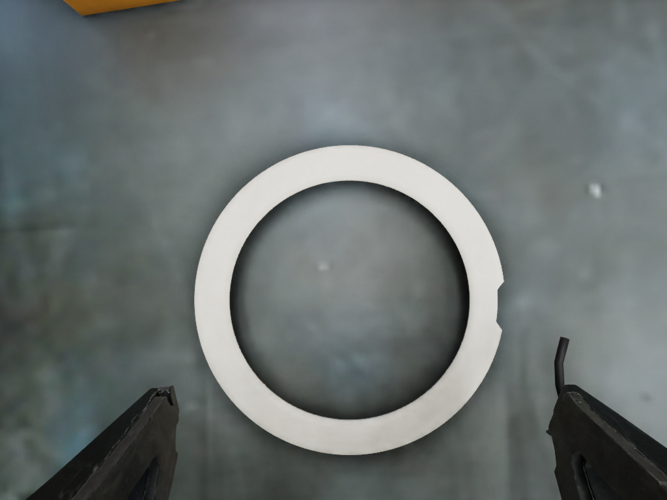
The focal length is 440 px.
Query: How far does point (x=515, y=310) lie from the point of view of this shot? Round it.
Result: 13 cm
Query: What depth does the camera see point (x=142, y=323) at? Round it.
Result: 13 cm
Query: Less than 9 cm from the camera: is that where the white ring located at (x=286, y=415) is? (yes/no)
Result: no
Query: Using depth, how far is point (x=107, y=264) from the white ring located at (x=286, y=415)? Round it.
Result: 7 cm
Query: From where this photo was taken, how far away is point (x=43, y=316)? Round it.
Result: 13 cm
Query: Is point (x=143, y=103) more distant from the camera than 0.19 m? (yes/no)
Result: no
